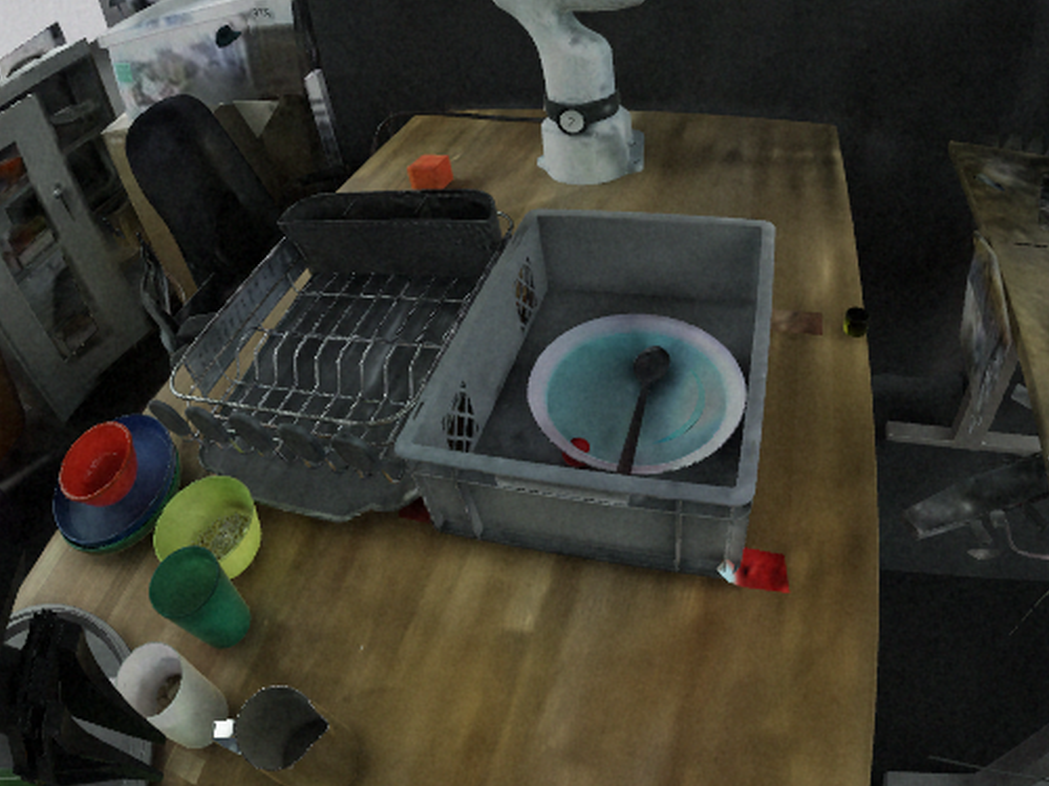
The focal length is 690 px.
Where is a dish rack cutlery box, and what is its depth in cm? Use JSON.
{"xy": [441, 242], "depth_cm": 79.2}
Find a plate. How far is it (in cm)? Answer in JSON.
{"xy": [584, 369], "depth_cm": 75.0}
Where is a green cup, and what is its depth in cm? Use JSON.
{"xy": [198, 594], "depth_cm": 57.1}
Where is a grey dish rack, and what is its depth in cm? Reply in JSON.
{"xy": [227, 344], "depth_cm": 75.8}
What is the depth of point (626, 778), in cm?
45.3
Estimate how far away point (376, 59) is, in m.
1.418
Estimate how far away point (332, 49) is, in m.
1.422
